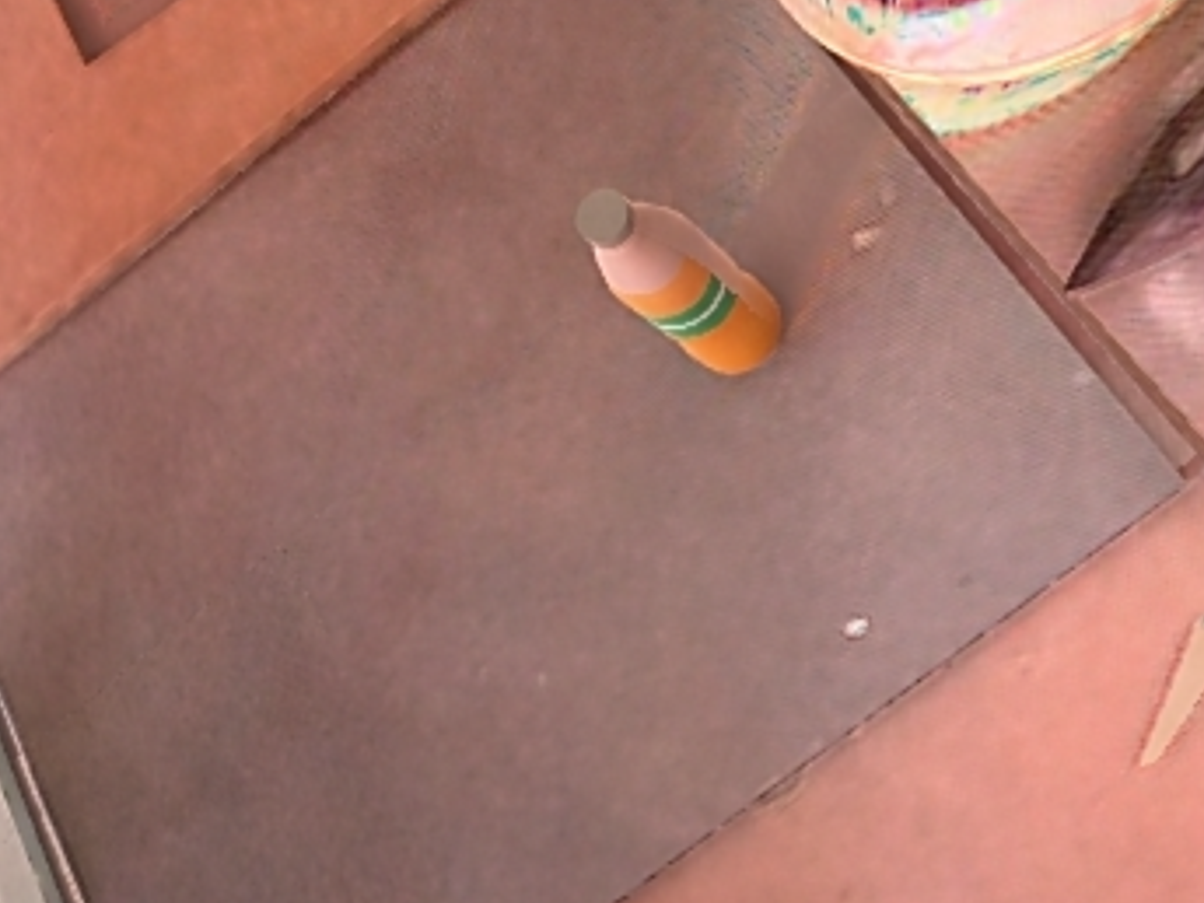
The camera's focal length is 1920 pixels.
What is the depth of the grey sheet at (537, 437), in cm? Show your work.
Physical size ≈ 68.4 cm
Opposite edges: (28, 812), (916, 160)
Size in the image = √((916 - 28)² + (812 - 160)²) = 1102 px
Distance from the camera = focal length × physical size / size in the image = 1920 × 68.4 / 1102 = 119.2 cm
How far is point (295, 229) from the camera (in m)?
1.281
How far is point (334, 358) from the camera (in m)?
1.231
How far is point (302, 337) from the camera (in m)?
1.248
